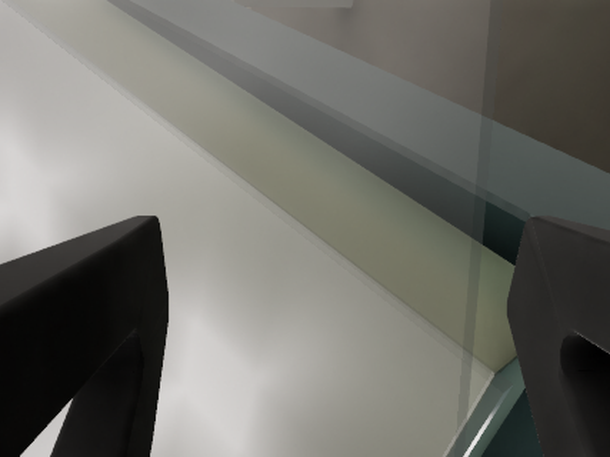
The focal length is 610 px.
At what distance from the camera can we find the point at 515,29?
854 millimetres

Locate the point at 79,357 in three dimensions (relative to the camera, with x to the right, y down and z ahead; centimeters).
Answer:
(-1.7, 1.0, 4.5)

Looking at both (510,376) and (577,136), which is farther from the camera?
(577,136)

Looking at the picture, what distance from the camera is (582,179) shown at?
4.76 inches

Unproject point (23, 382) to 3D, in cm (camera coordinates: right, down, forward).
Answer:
(-1.7, 0.9, 3.6)

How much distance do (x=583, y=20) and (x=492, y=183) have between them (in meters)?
0.798

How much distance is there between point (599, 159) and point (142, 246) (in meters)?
0.863

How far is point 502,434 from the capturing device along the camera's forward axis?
0.116 meters

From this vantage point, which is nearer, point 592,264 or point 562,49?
point 592,264

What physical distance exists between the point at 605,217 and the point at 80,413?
0.294ft

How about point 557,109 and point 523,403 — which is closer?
point 523,403

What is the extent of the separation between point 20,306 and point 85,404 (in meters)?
0.028

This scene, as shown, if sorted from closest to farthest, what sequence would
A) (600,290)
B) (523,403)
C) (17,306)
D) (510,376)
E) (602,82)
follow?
(17,306) < (600,290) < (510,376) < (523,403) < (602,82)

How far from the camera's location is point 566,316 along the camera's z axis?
0.062 m

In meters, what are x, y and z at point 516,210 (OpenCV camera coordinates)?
(0.035, -0.003, 0.103)

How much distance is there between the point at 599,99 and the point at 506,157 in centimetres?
77.5

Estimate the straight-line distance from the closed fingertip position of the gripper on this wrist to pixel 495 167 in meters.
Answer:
0.053

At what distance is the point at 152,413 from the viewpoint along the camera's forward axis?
67 millimetres

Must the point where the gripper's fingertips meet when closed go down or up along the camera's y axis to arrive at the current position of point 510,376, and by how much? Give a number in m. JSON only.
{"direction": "down", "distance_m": 0.017}

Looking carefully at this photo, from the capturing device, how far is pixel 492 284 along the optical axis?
98 mm

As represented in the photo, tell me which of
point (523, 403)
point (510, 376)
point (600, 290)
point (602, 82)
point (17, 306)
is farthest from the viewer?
point (602, 82)

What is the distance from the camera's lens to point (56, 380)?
4.1 cm

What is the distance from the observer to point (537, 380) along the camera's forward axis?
0.227ft

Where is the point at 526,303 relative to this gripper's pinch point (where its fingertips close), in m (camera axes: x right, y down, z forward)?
(0.022, 0.005, -0.003)

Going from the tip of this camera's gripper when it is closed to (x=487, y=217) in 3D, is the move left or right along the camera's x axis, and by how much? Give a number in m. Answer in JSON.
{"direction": "right", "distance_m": 0.027}

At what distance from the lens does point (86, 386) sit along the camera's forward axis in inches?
2.41
